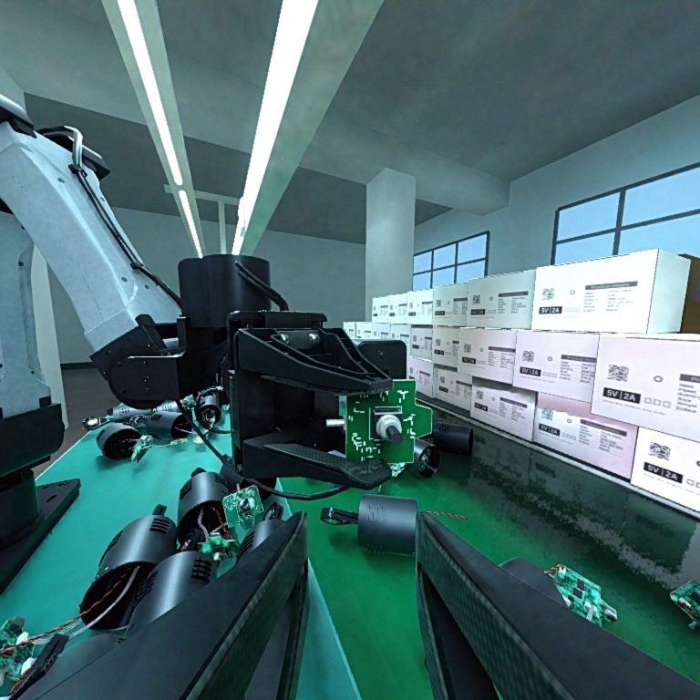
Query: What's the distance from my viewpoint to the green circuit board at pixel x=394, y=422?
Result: about 10.5 centimetres
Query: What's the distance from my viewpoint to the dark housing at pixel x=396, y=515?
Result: about 28.5 centimetres
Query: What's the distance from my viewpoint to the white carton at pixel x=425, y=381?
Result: about 88.5 centimetres
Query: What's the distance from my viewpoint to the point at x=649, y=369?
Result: about 33.1 centimetres
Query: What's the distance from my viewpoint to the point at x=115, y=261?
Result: about 22.1 centimetres
